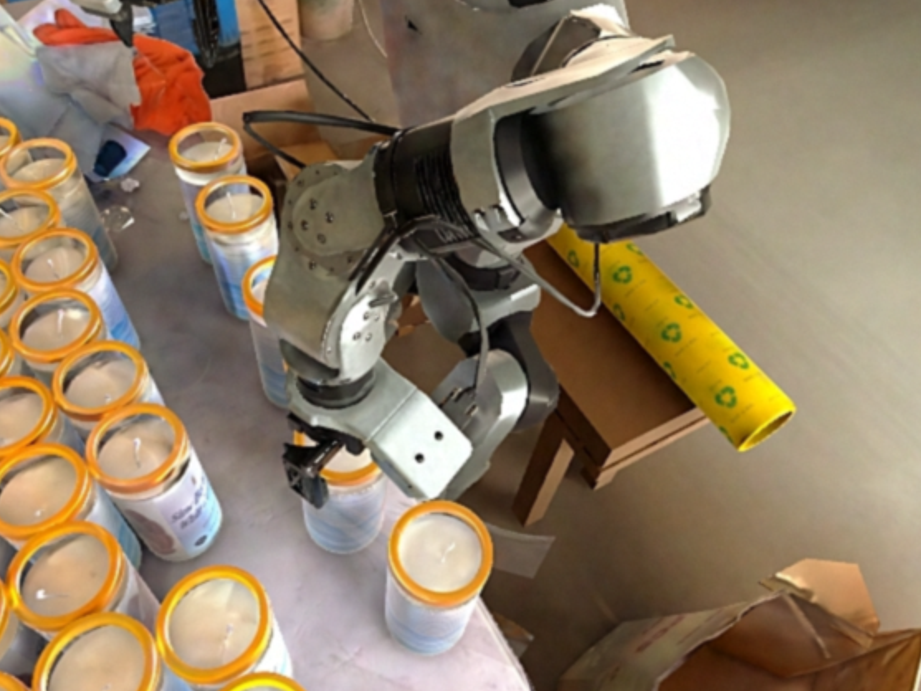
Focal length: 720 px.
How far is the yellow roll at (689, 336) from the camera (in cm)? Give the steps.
True size ~ 9.4 cm
Opposite edges: (661, 365), (709, 317)
Size in pixels = sqrt((709 - 661)**2 + (365 - 317)**2) = 68 px
Depth = focal length * true size / size in pixels = 720 * 9.4 / 68 = 99.5 cm
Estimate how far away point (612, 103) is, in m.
0.269
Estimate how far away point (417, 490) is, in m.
0.420
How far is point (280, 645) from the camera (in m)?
0.485
